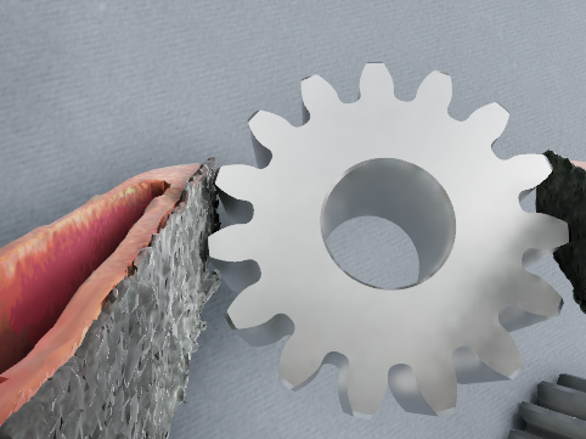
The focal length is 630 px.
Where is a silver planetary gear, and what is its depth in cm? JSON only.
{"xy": [317, 307], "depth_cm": 7.0}
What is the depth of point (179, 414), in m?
0.132
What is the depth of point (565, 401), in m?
0.165
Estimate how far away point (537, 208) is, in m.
0.087
